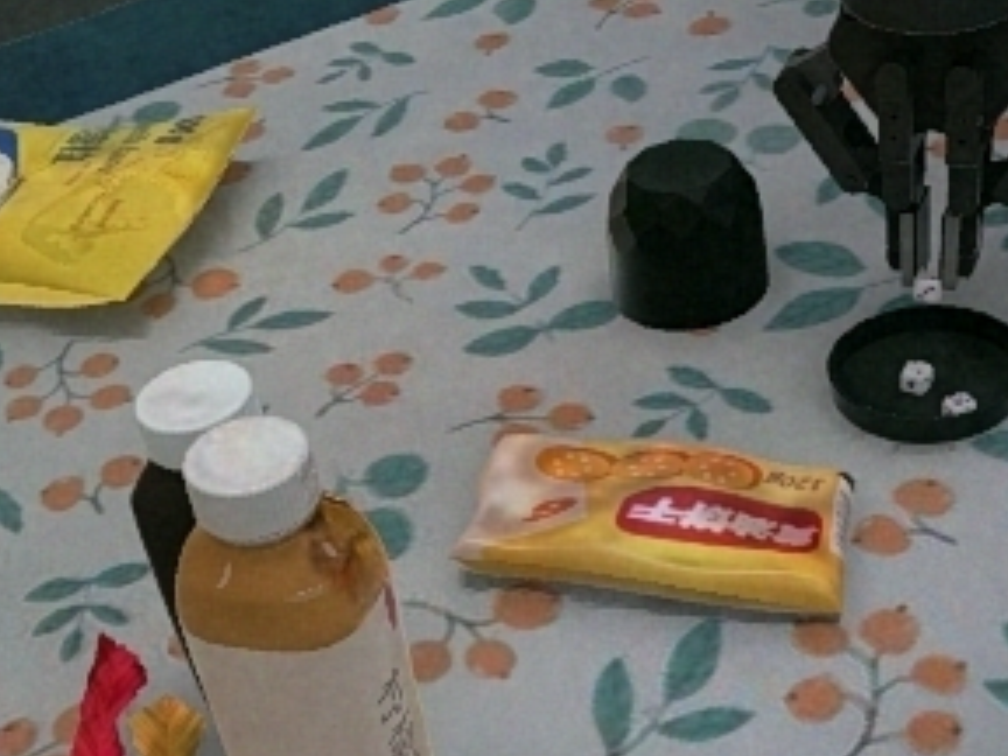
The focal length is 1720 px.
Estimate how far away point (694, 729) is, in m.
0.63
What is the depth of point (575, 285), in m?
0.86
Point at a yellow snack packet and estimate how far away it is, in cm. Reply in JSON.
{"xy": [708, 551], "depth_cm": 66.5}
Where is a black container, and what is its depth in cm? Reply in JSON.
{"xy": [698, 260], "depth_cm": 78.9}
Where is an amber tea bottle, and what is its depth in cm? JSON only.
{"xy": [348, 684], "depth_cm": 50.6}
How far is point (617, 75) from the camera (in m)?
1.02
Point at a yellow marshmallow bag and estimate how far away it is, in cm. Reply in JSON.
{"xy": [15, 176], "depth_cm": 97.0}
